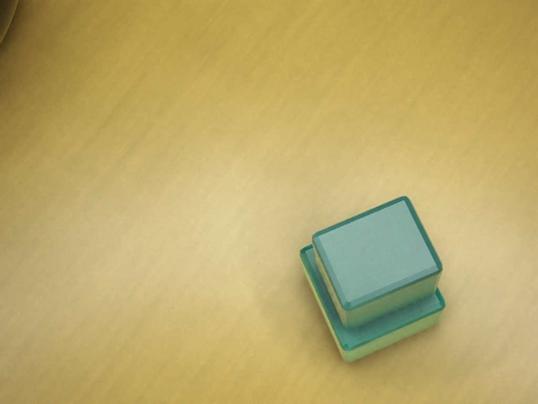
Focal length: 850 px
How wide does the hand have to open to take the grey-teal block @ <386, 239> (centimetres)? Round it.

3

